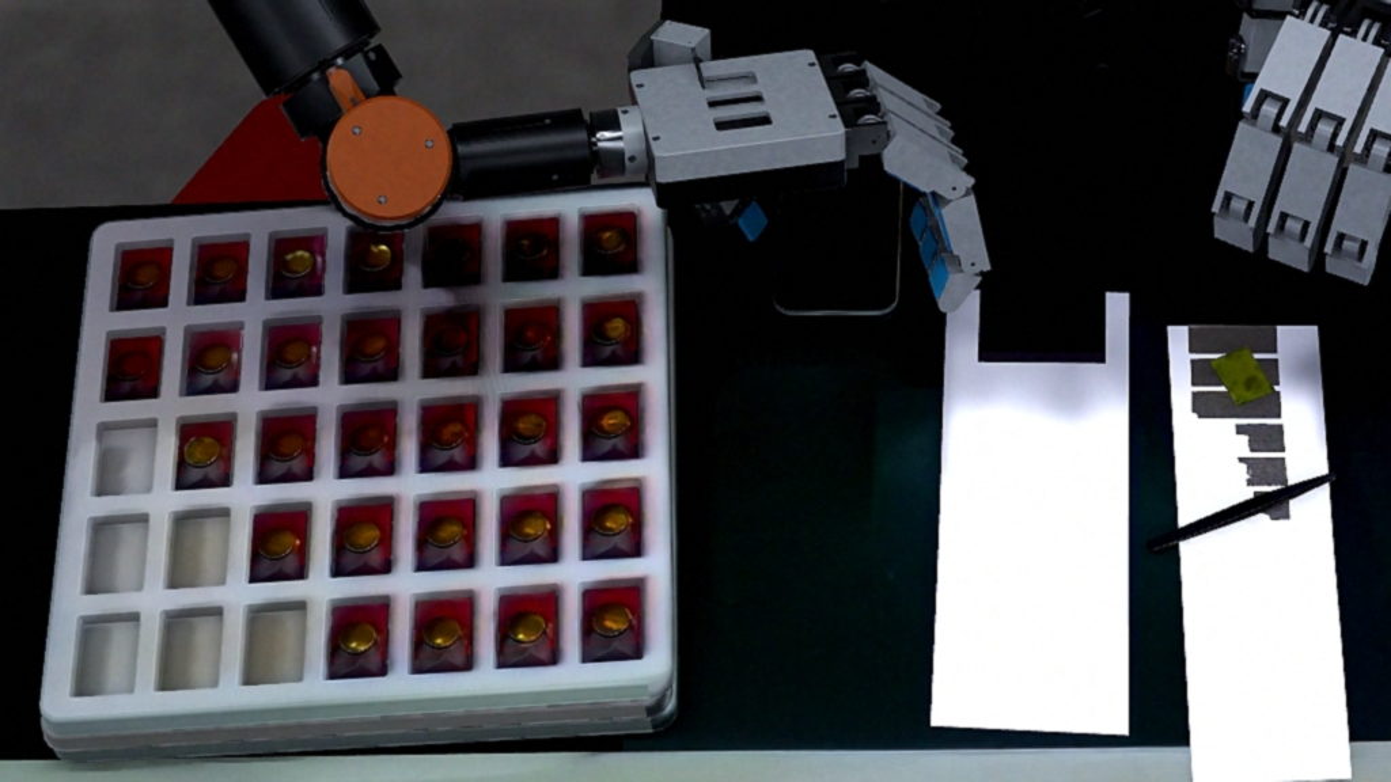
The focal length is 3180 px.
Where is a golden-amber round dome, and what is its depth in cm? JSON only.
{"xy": [534, 631], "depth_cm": 183.5}
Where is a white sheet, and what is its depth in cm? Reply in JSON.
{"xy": [1067, 520], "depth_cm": 189.5}
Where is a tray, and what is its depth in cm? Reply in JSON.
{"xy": [113, 756], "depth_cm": 186.3}
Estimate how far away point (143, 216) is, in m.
2.097
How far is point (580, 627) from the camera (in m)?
1.840
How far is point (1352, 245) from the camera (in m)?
1.784
